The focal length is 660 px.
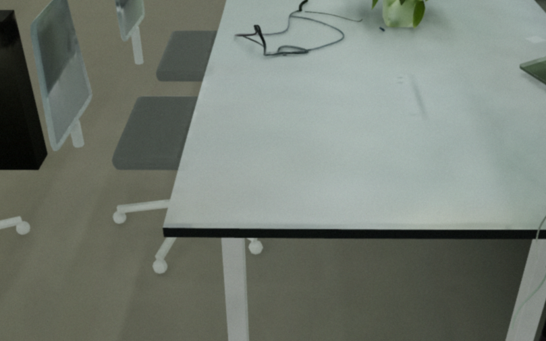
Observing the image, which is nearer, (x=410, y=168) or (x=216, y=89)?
(x=410, y=168)

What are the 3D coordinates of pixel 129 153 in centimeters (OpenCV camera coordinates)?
(-47.5, -5.7, 218.2)

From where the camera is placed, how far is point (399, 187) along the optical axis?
1493 mm

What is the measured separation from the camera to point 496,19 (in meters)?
2.36

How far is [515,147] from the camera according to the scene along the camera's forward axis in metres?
1.63

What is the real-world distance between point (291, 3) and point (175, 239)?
3.264ft

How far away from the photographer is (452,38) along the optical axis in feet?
7.30

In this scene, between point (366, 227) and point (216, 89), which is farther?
point (216, 89)

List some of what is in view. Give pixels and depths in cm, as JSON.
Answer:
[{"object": "black cord", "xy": [256, 27], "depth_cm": 210.7}]

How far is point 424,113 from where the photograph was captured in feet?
5.85

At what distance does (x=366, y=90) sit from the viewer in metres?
1.90

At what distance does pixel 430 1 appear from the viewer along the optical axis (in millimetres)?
2531

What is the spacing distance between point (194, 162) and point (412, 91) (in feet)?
2.27

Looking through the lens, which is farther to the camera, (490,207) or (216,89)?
(216,89)

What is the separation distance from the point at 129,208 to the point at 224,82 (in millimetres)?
827

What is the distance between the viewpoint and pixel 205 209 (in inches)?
56.38

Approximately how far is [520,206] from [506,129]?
0.34 metres

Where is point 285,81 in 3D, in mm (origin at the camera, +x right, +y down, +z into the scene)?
(38, -265, 1961)
